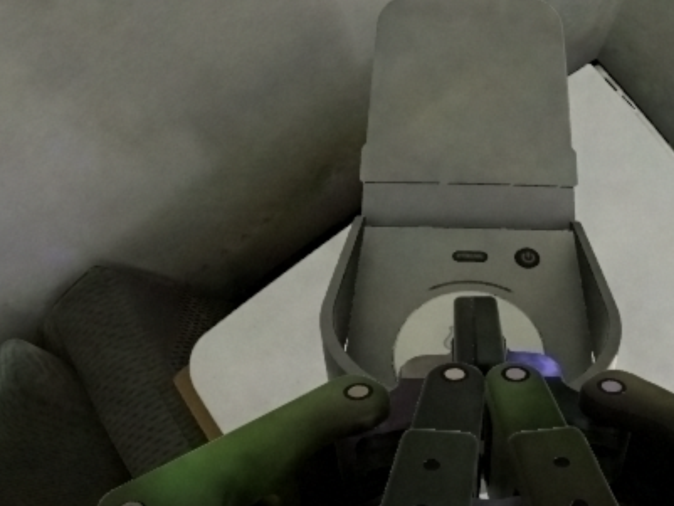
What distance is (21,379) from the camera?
1.840 feet

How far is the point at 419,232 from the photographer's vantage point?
0.790 ft

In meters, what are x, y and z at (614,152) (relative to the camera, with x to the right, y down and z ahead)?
(0.309, -0.118, 0.523)

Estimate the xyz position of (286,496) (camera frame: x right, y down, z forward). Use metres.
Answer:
(-0.010, 0.042, 0.085)

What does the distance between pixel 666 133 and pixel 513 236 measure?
3.634 feet

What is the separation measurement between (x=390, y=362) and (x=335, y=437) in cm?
11.5

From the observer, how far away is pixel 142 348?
669 millimetres

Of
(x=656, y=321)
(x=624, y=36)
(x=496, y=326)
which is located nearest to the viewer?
(x=496, y=326)

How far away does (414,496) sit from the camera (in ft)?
0.211

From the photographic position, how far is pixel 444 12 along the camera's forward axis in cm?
27.6

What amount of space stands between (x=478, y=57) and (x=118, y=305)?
1.945ft

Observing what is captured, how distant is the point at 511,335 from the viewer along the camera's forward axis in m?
0.199

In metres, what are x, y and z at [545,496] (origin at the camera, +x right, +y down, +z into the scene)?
(0.027, 0.033, 0.060)

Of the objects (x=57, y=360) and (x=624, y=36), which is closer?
(x=57, y=360)

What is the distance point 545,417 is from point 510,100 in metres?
0.215

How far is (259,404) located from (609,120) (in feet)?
1.678

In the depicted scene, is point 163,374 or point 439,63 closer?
point 439,63

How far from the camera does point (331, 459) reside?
0.105 m

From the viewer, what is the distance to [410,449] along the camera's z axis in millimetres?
74

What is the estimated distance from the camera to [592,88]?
54.2cm

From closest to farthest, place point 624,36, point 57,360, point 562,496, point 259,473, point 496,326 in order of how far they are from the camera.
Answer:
point 562,496 < point 259,473 < point 496,326 < point 57,360 < point 624,36

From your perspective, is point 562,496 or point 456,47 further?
point 456,47

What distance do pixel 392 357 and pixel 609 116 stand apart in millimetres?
479
